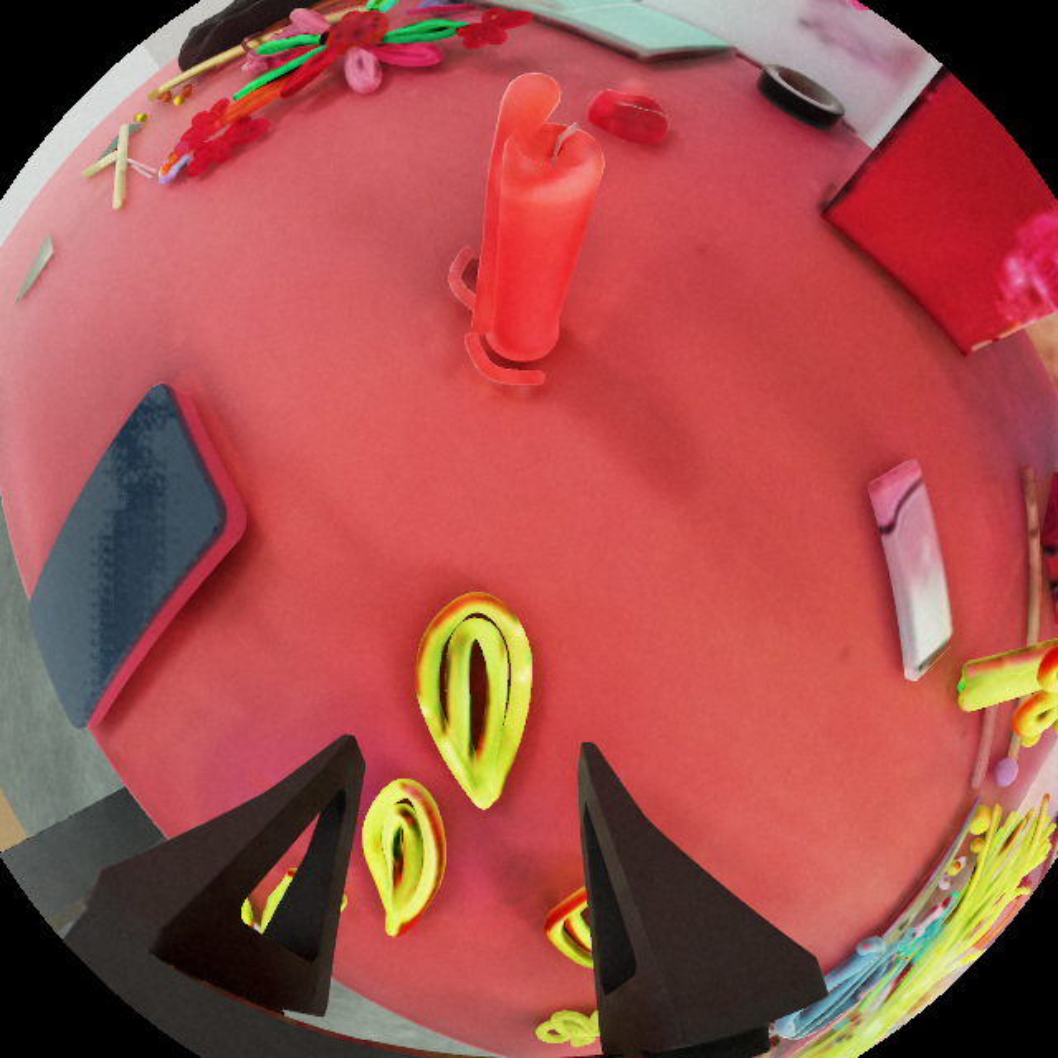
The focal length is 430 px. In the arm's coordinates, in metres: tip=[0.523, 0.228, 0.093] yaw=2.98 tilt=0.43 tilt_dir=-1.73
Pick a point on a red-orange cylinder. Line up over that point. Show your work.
Red-orange cylinder: at (538, 223)
Where the gripper would land: (475, 724)
Offset right in the picture ≈ 0.018 m
Offset up in the picture ≈ 0.118 m
Picture right, in the arm's axes = (cos(yaw), sin(yaw)) = (cos(2.98), sin(2.98)) = (-0.987, 0.161)
Picture up, in the arm's axes = (-sin(yaw), cos(yaw)) = (-0.161, -0.987)
Move = offset right * picture right + offset up * picture up = 0.018 * (-0.987, 0.161) + 0.118 * (-0.161, -0.987) = (-0.037, -0.114) m
Target = tip + move = (0.523, 0.228) + (-0.037, -0.114) = (0.486, 0.114) m
Length of the move = sqrt((-0.037)^2 + (-0.114)^2) = 0.120 m
Lined up before moving (within 0.02 m)? 0.120 >= 0.02, so no
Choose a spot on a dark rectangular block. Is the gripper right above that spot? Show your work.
Dark rectangular block: at (93, 566)
Where the gripper would land: (475, 724)
Offset right in the picture ≈ -0.159 m
Offset up in the picture ≈ 0.043 m
Picture right, in the arm's axes = (cos(yaw), sin(yaw)) = (cos(2.98), sin(2.98)) = (-0.987, 0.161)
Picture up, in the arm's axes = (-sin(yaw), cos(yaw)) = (-0.161, -0.987)
Move = offset right * picture right + offset up * picture up = -0.159 * (-0.987, 0.161) + 0.043 * (-0.161, -0.987) = (0.150, -0.068) m
Target = tip + move = (0.523, 0.228) + (0.150, -0.068) = (0.673, 0.160) m
Length of the move = sqrt(0.150^2 + (-0.068)^2) = 0.165 m
Lined up (within 0.02 m)? 0.165 >= 0.02, so no
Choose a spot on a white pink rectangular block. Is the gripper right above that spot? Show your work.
White pink rectangular block: at (913, 524)
Where the gripper would land: (475, 724)
Offset right in the picture ≈ 0.162 m
Offset up in the picture ≈ 0.062 m
Picture right, in the arm's axes = (cos(yaw), sin(yaw)) = (cos(2.98), sin(2.98)) = (-0.987, 0.161)
Picture up, in the arm's axes = (-sin(yaw), cos(yaw)) = (-0.161, -0.987)
Move = offset right * picture right + offset up * picture up = 0.162 * (-0.987, 0.161) + 0.062 * (-0.161, -0.987) = (-0.170, -0.035) m
Target = tip + move = (0.523, 0.228) + (-0.170, -0.035) = (0.353, 0.193) m
Length of the move = sqrt((-0.170)^2 + (-0.035)^2) = 0.174 m
Lined up (within 0.02 m)? 0.174 >= 0.02, so no
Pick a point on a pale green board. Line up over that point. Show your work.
Pale green board: at (650, 58)
Where the gripper would land: (475, 724)
Offset right in the picture ≈ 0.089 m
Offset up in the picture ≈ 0.345 m
Picture right, in the arm's axes = (cos(yaw), sin(yaw)) = (cos(2.98), sin(2.98)) = (-0.987, 0.161)
Picture up, in the arm's axes = (-sin(yaw), cos(yaw)) = (-0.161, -0.987)
Move = offset right * picture right + offset up * picture up = 0.089 * (-0.987, 0.161) + 0.345 * (-0.161, -0.987) = (-0.143, -0.326) m
Target = tip + move = (0.523, 0.228) + (-0.143, -0.326) = (0.380, -0.098) m
Length of the move = sqrt((-0.143)^2 + (-0.326)^2) = 0.356 m
Lined up before moving (within 0.02 m)? 0.356 >= 0.02, so no
